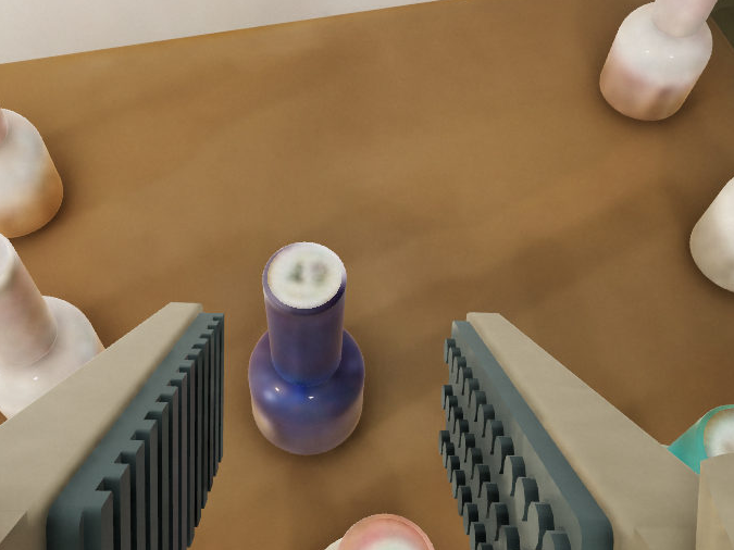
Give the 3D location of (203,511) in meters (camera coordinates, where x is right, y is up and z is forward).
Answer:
(-0.041, -0.060, 0.200)

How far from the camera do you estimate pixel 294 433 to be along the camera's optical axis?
0.193 m

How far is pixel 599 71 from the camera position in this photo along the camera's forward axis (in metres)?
0.286

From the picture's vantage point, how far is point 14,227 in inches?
9.10

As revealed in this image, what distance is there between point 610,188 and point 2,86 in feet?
0.680

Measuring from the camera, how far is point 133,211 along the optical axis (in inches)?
9.63

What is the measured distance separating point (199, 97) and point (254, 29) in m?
0.037

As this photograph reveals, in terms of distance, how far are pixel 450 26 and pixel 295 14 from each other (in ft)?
0.192

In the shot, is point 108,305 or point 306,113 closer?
point 108,305

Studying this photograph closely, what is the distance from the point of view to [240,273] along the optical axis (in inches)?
9.28

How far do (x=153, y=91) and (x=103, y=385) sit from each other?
0.221 m

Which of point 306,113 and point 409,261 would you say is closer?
point 409,261

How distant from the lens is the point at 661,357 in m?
0.230

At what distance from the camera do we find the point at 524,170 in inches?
10.29

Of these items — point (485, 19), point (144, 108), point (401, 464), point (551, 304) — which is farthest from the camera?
point (485, 19)

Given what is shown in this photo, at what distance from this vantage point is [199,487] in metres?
0.084

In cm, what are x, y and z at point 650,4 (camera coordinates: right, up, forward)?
(9.3, 8.8, 25.9)
